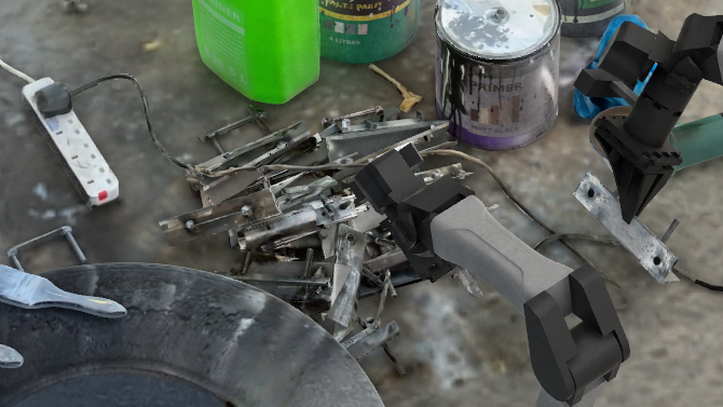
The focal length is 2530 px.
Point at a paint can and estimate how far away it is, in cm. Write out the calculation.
Pixel: (475, 102)
Edges: (435, 59), (558, 59)
Apparent size = 558 - 435 = 123 px
Physical size ≈ 16.4 cm
Distance = focal length × physical size / apparent size = 2530 × 16.4 / 123 = 337.3 cm
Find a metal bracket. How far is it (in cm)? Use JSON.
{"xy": [196, 221], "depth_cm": 328.0}
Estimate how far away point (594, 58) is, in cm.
347.1
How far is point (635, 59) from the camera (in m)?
3.08
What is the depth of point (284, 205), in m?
3.29
